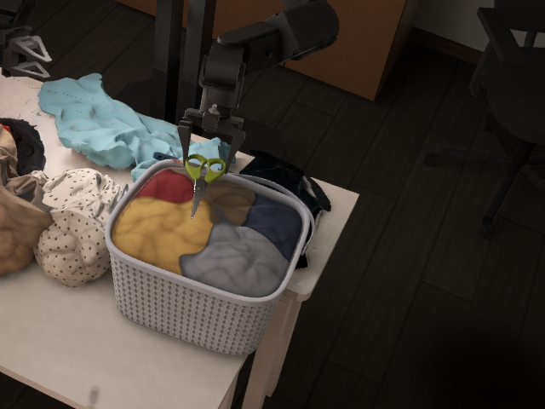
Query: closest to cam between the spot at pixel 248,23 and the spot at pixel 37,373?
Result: the spot at pixel 37,373
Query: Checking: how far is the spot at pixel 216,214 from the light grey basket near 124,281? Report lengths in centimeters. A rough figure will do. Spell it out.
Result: twenty-one centimetres
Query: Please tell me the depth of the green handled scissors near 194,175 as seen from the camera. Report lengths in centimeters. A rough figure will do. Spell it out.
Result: one hundred forty-one centimetres
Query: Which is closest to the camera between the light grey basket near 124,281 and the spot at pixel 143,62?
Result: the light grey basket near 124,281
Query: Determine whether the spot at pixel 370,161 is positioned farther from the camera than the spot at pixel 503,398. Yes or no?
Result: yes
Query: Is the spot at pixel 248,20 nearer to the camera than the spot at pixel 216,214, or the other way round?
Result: the spot at pixel 216,214
